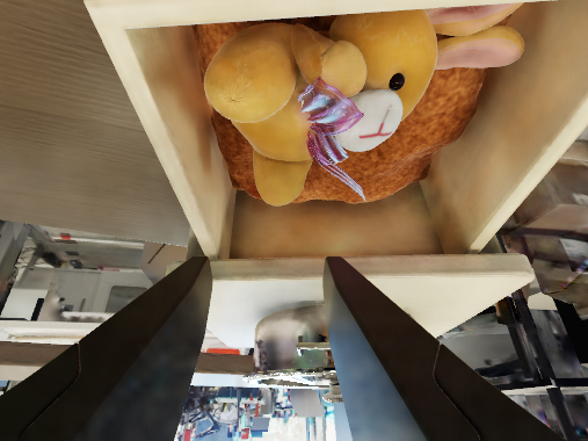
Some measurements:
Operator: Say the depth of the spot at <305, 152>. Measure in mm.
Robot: 100 mm
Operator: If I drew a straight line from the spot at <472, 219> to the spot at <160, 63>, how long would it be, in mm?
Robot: 121 mm
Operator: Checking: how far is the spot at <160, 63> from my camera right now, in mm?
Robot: 82 mm
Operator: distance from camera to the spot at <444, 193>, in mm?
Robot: 155 mm
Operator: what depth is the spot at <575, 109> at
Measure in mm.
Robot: 84 mm
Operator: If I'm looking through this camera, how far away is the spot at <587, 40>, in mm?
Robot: 80 mm
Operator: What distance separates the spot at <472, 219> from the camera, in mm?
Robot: 133 mm
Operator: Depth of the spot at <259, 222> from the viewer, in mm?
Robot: 171 mm
